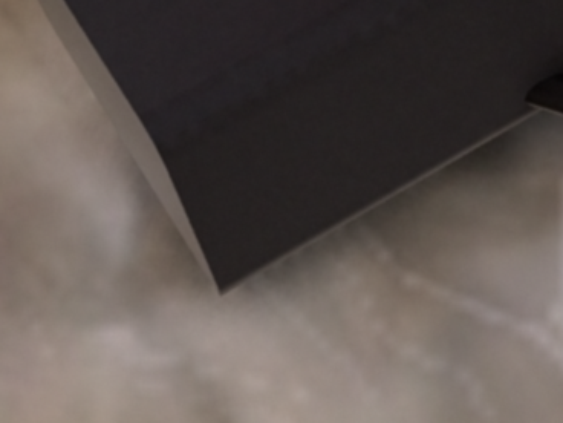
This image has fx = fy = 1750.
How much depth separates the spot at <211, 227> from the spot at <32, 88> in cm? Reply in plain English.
From the viewpoint, the spot at <32, 88> is farther than the spot at <211, 227> by approximately 5 cm.
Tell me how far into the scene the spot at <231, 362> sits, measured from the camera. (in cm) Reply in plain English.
From the viewpoint of this photo, the spot at <231, 362> is 18 cm away.
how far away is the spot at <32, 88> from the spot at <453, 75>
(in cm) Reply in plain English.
The direct distance between the spot at <453, 75> and the spot at <32, 88> works out to 6 cm.
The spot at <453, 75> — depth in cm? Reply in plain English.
The z-distance from the camera to the spot at <453, 75> is 16 cm.
